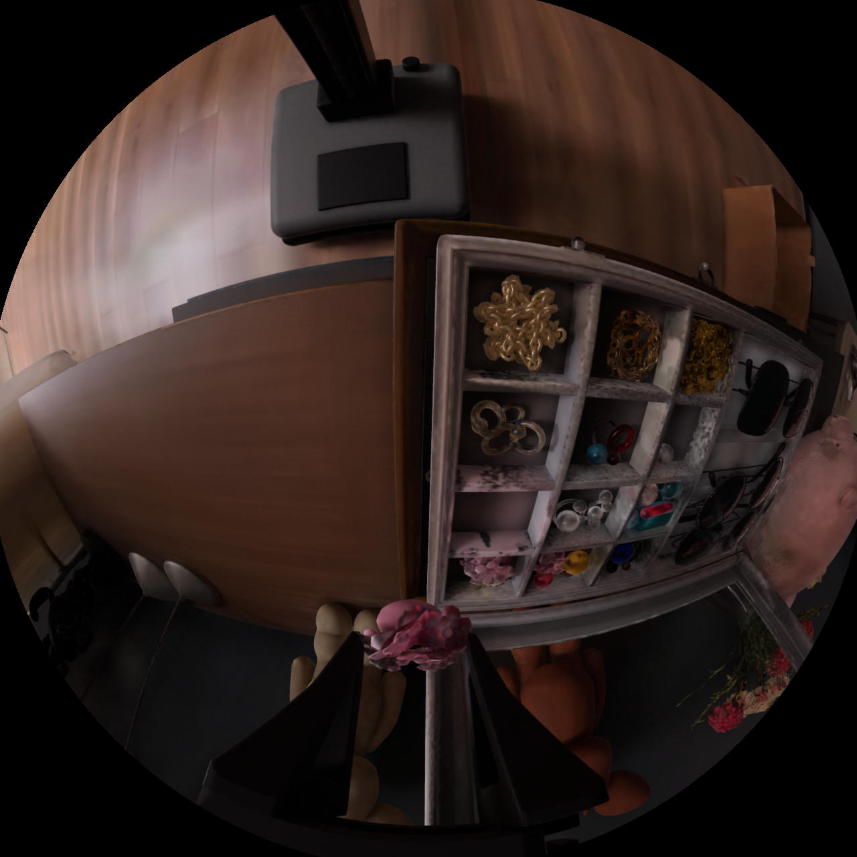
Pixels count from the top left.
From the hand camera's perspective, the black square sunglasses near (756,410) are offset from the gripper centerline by 8.5 cm up.
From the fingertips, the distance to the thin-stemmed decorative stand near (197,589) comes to 37.5 cm.
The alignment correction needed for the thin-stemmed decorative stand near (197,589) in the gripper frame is 29.9 cm to the left and 18.3 cm down.
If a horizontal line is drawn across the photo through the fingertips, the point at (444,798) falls below it.
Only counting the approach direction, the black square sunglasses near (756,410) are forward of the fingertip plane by 3.8 cm.
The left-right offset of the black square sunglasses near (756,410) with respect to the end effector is 20.3 cm to the right.
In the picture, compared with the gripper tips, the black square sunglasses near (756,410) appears higher.
